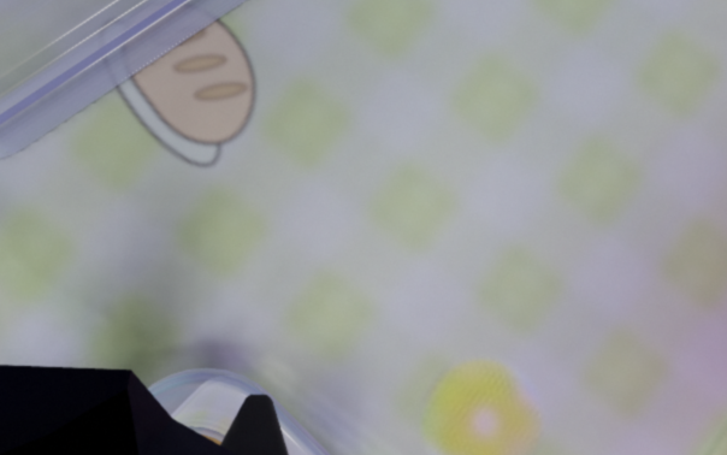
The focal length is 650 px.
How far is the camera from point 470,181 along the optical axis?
9.10 inches

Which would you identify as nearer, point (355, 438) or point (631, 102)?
point (355, 438)

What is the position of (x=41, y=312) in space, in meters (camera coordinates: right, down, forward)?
(-0.108, 0.028, 0.207)

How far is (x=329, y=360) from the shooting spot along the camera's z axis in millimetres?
220

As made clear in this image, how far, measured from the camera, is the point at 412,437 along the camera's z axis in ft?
0.73

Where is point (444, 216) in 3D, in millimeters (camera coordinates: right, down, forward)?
(27, -4, 229)

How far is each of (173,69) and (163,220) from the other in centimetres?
5.2

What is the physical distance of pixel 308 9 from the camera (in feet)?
0.74

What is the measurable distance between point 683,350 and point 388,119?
0.426 feet

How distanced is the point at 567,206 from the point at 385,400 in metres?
0.09

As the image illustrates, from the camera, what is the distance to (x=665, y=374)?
23.6 centimetres

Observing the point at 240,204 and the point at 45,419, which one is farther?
the point at 240,204

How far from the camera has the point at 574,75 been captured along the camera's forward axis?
0.24 metres

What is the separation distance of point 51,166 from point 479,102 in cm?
14.9

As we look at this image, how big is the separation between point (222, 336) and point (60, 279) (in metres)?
0.06

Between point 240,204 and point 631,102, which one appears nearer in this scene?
point 240,204

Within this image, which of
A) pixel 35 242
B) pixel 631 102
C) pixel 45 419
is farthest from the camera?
pixel 631 102

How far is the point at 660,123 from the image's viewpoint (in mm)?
242

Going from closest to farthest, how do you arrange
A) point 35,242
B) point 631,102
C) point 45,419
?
point 45,419
point 35,242
point 631,102

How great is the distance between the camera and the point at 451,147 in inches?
9.10

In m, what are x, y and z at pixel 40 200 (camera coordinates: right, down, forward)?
(-0.109, -0.009, 0.209)

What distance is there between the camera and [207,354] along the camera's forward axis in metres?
0.21

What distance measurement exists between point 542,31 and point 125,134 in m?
0.15
